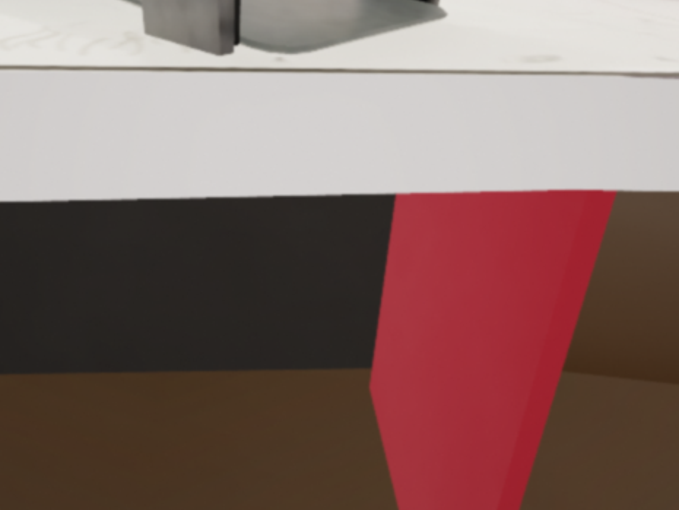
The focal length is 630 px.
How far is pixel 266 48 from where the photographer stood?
0.413ft

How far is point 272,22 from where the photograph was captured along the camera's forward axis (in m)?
0.14

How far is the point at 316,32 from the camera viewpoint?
0.14m

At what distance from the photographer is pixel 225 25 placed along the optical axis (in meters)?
0.12

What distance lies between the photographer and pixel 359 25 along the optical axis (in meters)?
0.15

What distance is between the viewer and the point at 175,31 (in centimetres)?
12.9

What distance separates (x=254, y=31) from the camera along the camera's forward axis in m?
0.13
